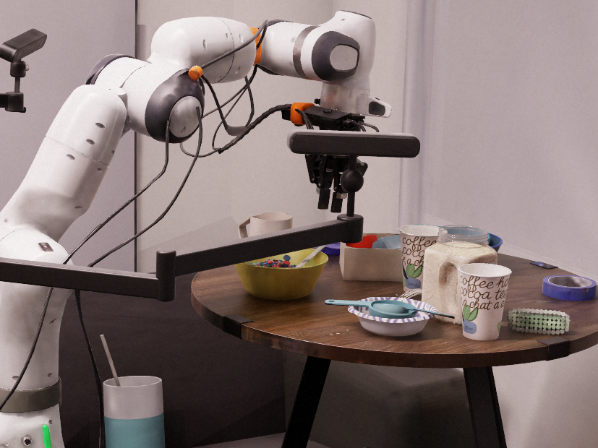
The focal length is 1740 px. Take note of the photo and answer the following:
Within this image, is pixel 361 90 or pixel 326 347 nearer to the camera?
pixel 326 347

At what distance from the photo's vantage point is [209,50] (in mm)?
2799

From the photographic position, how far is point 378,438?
13.347 ft

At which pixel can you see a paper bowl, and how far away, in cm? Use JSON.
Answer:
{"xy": [387, 326], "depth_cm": 286.2}

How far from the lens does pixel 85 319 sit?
4.177 meters

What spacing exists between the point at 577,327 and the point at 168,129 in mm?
802

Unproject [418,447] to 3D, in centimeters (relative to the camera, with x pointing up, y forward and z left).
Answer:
(-51.8, 403.4, -27.6)

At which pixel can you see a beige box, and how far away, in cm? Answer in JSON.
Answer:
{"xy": [368, 270], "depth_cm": 322.7}

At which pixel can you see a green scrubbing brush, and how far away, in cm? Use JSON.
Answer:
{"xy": [541, 321], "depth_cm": 293.0}

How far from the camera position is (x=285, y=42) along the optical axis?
3051 mm

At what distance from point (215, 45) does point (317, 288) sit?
56.6 cm

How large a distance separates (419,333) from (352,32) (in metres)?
0.555

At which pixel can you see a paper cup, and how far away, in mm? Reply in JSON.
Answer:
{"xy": [479, 316], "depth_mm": 2867}

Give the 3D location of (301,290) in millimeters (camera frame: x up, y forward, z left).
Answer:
(-117, 3072, -5)

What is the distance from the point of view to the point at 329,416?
425.5cm

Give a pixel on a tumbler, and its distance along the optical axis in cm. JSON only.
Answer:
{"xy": [126, 423], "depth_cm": 403.4}

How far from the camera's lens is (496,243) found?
10.913ft

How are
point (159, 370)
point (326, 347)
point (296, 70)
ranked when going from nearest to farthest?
point (326, 347) < point (296, 70) < point (159, 370)

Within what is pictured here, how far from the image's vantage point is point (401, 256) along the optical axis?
3.157 m

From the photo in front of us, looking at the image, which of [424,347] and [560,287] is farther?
[560,287]

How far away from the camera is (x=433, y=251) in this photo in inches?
116.99

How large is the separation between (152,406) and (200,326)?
1.095 ft
